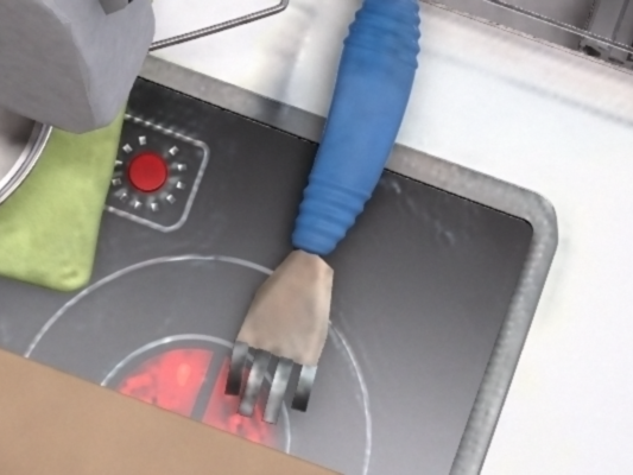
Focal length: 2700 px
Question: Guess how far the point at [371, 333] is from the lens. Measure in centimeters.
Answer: Roughly 80.4 centimeters.

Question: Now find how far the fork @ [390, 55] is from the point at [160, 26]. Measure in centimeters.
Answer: 7.2 centimeters or so.

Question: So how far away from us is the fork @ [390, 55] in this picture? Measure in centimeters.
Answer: Maybe 80.0 centimeters.

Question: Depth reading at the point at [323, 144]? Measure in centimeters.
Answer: Somewhere near 80.0 centimeters.

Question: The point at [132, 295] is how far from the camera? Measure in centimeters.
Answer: Depth: 80.5 centimeters.

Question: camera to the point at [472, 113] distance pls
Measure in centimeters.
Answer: Estimated at 81.6 centimeters.

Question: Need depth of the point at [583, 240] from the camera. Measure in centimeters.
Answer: It's roughly 81.1 centimeters from the lens.

